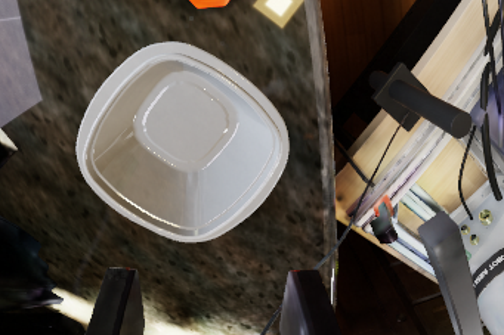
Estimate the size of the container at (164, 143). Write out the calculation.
Actual span ≈ 17.5 cm
Opposite edges: (99, 89), (264, 199)
Span in pixels = √((264 − 99)² + (199 − 89)²) = 198 px
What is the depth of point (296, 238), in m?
0.450
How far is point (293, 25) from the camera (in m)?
0.356
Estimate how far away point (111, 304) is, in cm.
6.6
